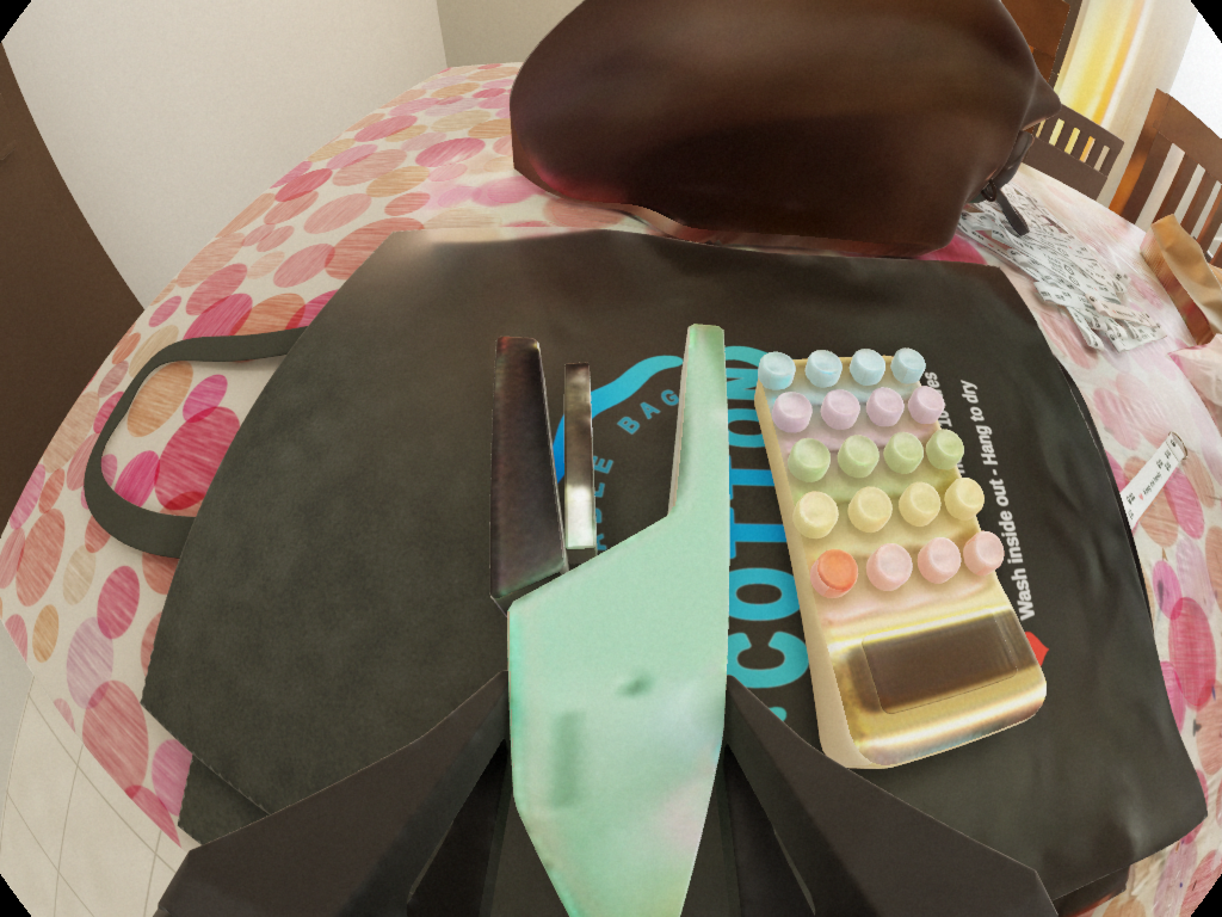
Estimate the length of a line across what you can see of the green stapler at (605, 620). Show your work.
Real size ~ 4.4 cm
Edges: (507, 620), (727, 620)
Size in pixels = 727 - 507 = 220 px
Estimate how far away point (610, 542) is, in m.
0.165
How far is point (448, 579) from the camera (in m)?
0.159
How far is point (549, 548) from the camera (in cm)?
10.7
